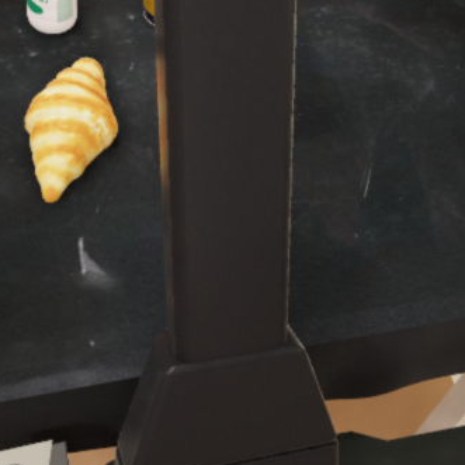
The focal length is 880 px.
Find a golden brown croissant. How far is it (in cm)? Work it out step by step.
Position in the image: (79, 104)
Edge pixels: (35, 96), (96, 155)
Size in pixels = √((96 - 35)² + (155 - 96)²) = 85 px
Physical size ≈ 7.6 cm
Distance = focal length × physical size / size in pixels = 880 × 7.6 / 85 = 78.7 cm
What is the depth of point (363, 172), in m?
0.83
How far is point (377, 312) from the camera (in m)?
0.74
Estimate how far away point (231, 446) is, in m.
0.56
